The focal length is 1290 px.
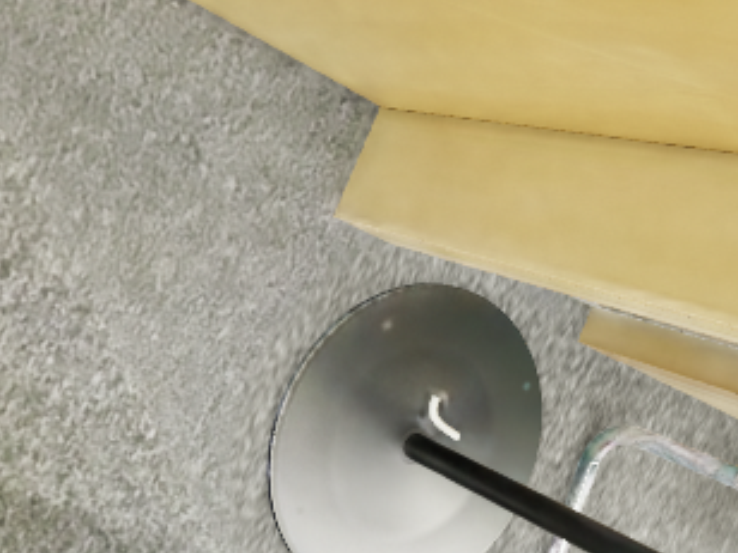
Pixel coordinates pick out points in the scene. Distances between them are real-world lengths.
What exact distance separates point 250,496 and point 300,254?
0.249 meters

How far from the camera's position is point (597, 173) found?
1039 mm

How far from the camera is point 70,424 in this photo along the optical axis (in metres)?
1.170

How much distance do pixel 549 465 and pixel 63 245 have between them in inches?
25.88

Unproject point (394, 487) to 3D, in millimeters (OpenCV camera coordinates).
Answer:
(24, 223, 1386)

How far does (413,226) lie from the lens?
3.895ft

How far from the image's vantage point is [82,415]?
1.175 meters

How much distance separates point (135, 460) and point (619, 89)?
0.583m

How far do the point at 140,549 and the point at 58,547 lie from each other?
0.281 ft

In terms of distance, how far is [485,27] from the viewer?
0.878 meters

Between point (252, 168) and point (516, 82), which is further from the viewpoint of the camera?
point (252, 168)

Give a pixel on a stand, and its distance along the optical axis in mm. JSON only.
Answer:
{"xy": [367, 439], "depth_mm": 1355}

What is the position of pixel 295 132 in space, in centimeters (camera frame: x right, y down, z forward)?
(-7.1, -13.8, 124.6)

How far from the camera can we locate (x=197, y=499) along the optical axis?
4.141ft

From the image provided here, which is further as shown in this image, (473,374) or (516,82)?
(473,374)

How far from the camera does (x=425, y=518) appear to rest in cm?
142.0

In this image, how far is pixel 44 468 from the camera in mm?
1163
